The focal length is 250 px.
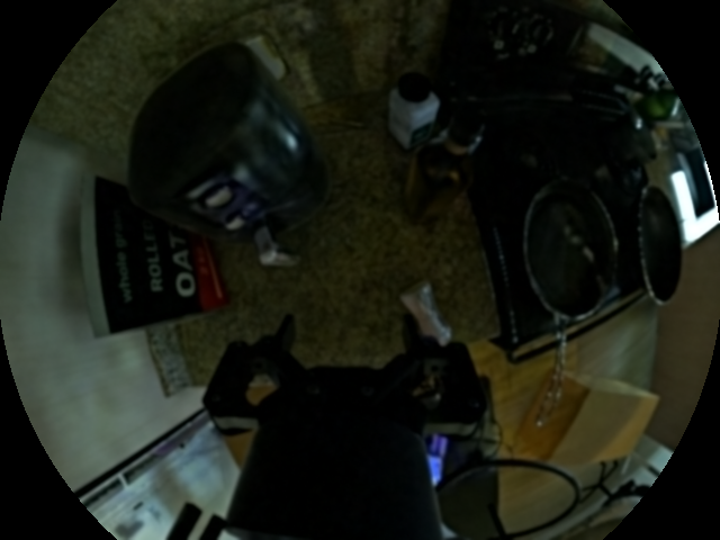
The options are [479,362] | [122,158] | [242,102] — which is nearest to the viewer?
[242,102]

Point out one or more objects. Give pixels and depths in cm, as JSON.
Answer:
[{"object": "frying pan", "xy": [573, 222], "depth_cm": 41.2}, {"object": "black air fryer", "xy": [182, 158], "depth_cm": 19.7}, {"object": "brown bottle", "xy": [429, 177], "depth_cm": 28.7}]

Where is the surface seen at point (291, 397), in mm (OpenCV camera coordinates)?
(-33, 62, 108)

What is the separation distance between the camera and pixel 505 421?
4.199 feet

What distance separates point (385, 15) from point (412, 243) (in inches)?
18.08

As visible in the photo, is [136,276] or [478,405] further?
[136,276]

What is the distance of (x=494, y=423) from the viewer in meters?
0.585

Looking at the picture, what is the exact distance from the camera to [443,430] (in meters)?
0.100

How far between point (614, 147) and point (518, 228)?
1.576 feet

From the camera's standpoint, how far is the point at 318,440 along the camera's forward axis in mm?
61

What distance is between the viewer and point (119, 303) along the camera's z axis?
0.242m

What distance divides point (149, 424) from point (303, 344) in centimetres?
45.3

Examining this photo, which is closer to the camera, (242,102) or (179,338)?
(242,102)

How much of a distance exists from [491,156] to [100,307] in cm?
75.2

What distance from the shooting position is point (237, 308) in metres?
0.525

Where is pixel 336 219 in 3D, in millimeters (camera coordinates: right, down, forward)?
(-47, -103, 507)

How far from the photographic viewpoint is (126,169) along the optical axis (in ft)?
0.691

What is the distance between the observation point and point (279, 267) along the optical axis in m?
0.517
